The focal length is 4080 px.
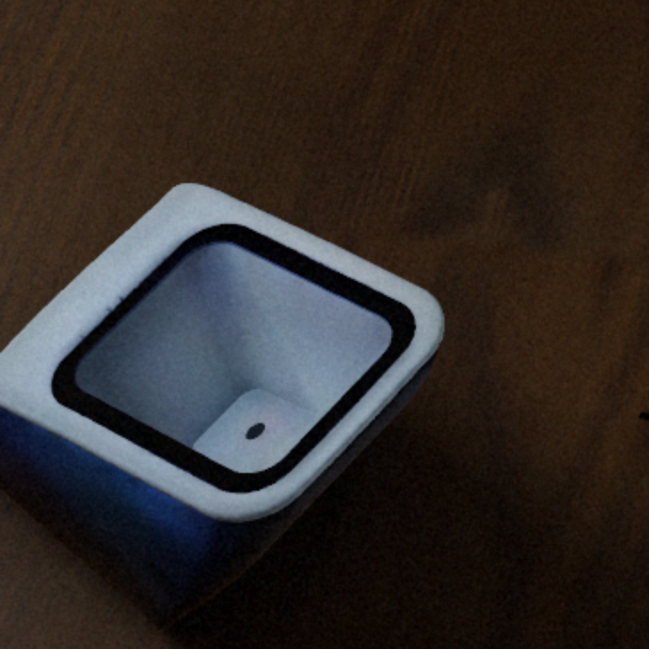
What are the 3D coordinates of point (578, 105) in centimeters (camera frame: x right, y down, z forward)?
(7.5, -6.4, 120.3)

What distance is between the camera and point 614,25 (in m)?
1.217

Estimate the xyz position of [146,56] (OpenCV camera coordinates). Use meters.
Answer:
(-0.053, -0.079, 1.210)

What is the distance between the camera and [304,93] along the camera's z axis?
1.204 m

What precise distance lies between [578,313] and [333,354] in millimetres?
108

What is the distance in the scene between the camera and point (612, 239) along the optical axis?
1180 millimetres

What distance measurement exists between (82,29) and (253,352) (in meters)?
0.153

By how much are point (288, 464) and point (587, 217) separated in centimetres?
18.1

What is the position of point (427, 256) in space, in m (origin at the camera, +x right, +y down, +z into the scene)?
(0.030, -0.019, 1.176)

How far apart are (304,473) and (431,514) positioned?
0.106 metres

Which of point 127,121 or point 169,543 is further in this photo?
point 127,121

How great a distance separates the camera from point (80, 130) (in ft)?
3.925

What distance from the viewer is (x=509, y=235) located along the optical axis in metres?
1.180

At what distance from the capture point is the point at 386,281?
42.25 inches

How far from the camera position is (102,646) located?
3.647 ft

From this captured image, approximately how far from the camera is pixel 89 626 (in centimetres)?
111.5

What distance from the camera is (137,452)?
1.053 metres

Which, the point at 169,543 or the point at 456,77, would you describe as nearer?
the point at 169,543

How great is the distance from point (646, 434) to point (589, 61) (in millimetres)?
127

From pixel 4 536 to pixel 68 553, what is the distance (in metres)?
0.019
